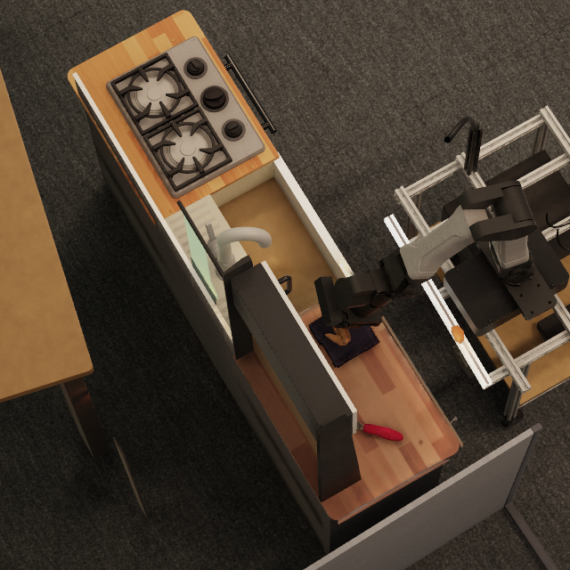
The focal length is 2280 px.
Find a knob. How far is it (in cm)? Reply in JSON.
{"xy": [214, 93], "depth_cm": 460.3}
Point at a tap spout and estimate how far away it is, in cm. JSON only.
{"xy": [258, 236], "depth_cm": 431.5}
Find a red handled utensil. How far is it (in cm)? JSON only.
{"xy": [392, 434], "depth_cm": 439.2}
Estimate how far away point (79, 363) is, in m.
4.265
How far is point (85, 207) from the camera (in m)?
5.128
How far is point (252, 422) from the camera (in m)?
4.876
